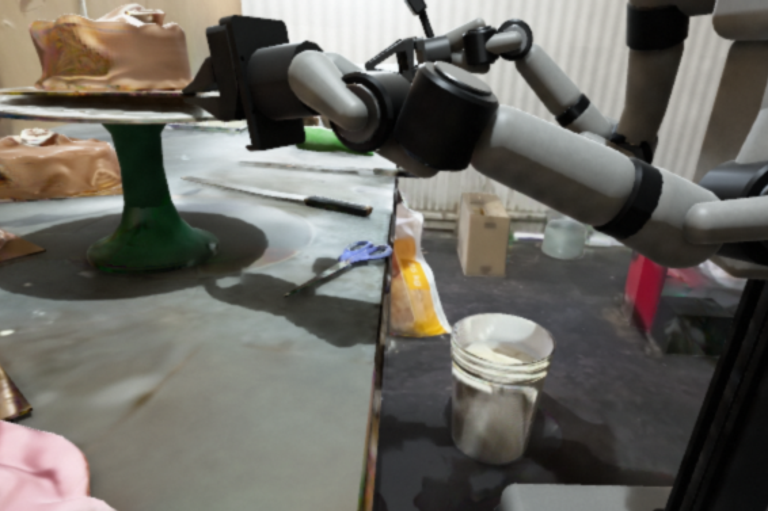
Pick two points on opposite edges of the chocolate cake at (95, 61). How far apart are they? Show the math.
True size ≈ 6.3 cm
Endpoints: (95, 94), (96, 20)
Size in pixels = √((96 - 95)² + (94 - 20)²) = 74 px
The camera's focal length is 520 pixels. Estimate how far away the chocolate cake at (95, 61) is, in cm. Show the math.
Depth = focal length · true size / size in pixels = 520 · 6.3 / 74 = 44.3 cm
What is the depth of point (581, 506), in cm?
115.0
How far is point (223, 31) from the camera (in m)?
0.399
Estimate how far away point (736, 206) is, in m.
0.389
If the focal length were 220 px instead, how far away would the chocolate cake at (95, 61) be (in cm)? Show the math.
Depth = focal length · true size / size in pixels = 220 · 6.3 / 74 = 18.7 cm
